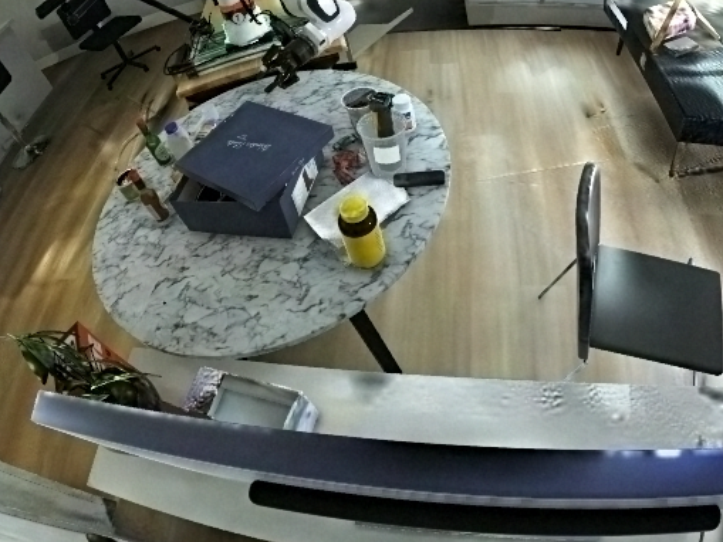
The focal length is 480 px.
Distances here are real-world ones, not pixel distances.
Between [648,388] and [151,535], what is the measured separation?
1.665 meters

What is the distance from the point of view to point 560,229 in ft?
6.226

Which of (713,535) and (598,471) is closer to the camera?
(598,471)

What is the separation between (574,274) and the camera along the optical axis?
1.767 m

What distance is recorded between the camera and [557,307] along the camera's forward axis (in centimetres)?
170.4

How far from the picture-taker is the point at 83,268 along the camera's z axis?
2.332 meters

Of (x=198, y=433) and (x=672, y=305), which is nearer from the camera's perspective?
(x=198, y=433)

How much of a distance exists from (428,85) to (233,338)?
2.113 metres

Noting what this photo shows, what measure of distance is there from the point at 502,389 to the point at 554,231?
3.729 ft

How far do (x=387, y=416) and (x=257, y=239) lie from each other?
0.516m

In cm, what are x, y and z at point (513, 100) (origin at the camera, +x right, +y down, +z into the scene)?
(82.0, -92.7, 241.8)

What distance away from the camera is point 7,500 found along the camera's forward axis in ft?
3.457

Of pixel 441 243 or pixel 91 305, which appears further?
pixel 91 305

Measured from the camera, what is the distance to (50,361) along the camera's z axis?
64.3 centimetres

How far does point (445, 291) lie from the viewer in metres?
1.832

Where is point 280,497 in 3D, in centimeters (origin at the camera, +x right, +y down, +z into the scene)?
(-9.4, 26.7, 52.1)

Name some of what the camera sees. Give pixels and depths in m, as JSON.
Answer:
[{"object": "television", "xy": [347, 473], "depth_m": 0.334}, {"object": "potted plant", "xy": [138, 389], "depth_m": 0.830}, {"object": "dark grey chair", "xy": [647, 304], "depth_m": 1.132}]

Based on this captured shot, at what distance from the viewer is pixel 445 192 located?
111.8 centimetres
